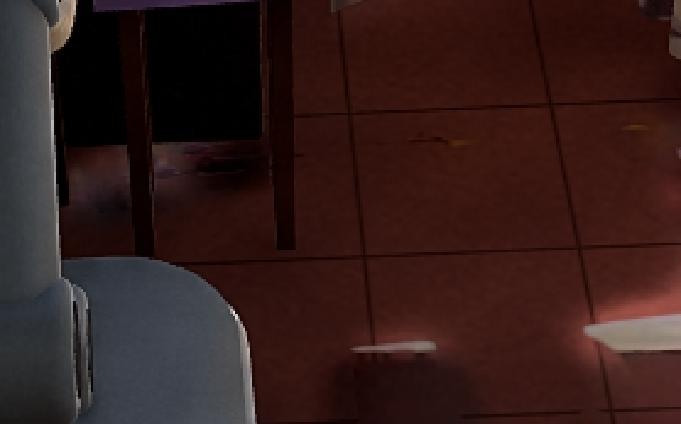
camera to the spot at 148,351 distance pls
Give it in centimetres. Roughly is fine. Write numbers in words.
two hundred eighty-eight centimetres
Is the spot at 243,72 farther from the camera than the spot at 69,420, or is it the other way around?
the spot at 243,72
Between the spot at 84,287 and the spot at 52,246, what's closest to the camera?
the spot at 52,246
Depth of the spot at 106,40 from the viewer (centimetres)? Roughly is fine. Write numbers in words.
three hundred forty centimetres
